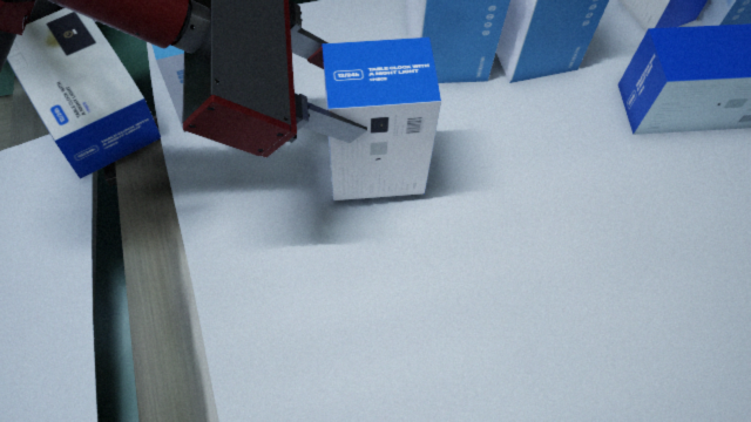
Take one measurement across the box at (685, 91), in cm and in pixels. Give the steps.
Physical size: about 11.9 cm
Endpoints: (682, 27), (687, 131)
Apparent size = sqrt((687 - 682)^2 + (131 - 27)^2) = 104 px
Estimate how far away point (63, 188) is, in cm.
73.1
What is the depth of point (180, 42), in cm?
50.8
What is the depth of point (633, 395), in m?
0.64
